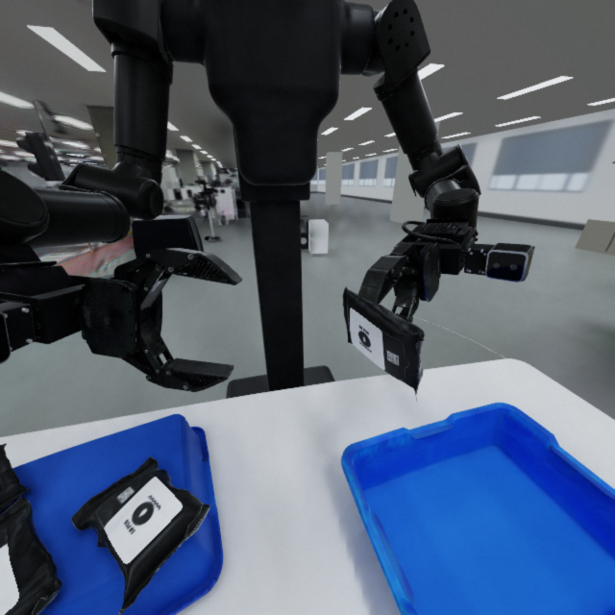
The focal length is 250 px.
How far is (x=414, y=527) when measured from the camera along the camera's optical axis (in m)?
0.338

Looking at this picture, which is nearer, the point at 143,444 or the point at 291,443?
the point at 143,444

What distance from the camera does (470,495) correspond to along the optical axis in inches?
14.63

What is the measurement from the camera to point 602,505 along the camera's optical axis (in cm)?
31.9

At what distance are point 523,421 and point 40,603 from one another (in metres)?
0.603

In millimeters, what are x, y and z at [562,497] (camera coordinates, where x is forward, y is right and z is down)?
(354, 360, 268)

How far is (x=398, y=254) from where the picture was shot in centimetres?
31.5

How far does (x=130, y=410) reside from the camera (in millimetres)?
1478

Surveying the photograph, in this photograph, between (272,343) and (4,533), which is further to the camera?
(272,343)

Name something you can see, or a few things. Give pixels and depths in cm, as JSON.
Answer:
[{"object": "black packet", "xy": [368, 324], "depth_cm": 26.8}]

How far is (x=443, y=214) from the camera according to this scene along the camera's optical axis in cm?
45.7

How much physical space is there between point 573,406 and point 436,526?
0.424 metres

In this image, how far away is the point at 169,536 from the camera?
0.787ft

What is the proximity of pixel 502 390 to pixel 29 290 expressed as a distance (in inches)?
31.73

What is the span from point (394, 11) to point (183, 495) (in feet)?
2.618

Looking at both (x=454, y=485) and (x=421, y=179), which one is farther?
(x=421, y=179)

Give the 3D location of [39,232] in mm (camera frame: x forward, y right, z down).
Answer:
(268, -286, -81)

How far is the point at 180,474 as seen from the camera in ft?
1.075
